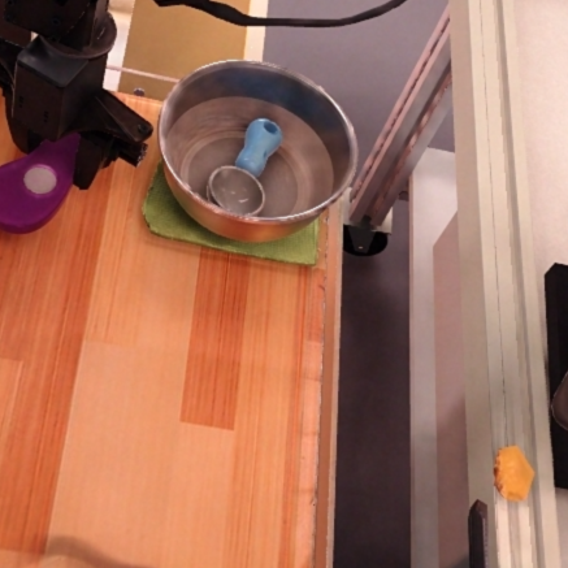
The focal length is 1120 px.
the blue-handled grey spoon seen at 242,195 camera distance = 693 millimeters
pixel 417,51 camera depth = 1559 millimeters
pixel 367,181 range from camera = 1221 millimeters
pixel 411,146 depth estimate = 1172 millimeters
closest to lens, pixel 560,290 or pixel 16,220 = Pixel 16,220
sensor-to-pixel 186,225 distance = 681 millimeters
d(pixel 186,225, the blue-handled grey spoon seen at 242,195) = 40 millimeters
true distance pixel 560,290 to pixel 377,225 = 567 millimeters
